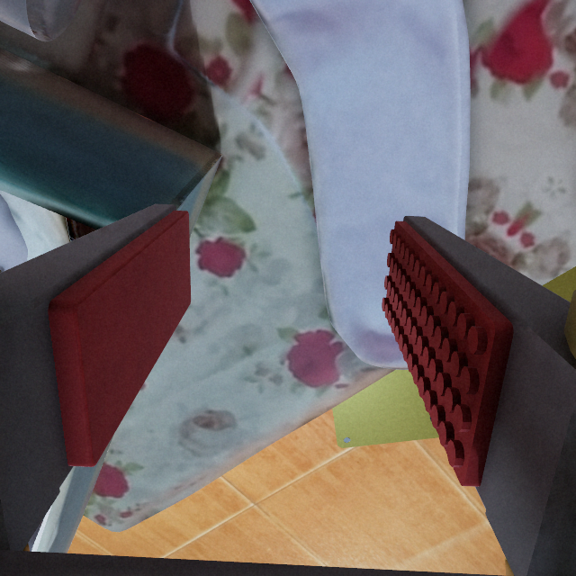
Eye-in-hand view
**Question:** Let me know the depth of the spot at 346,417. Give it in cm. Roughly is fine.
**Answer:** Approx. 87 centimetres

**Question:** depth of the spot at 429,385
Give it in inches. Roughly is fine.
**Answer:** Approx. 3 inches

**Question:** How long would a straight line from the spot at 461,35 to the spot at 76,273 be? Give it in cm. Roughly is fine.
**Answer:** Approx. 21 centimetres

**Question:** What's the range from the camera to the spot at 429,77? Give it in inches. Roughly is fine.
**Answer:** Approx. 9 inches

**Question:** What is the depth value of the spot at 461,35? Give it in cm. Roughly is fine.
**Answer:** Approx. 21 centimetres

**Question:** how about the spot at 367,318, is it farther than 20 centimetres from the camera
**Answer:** Yes

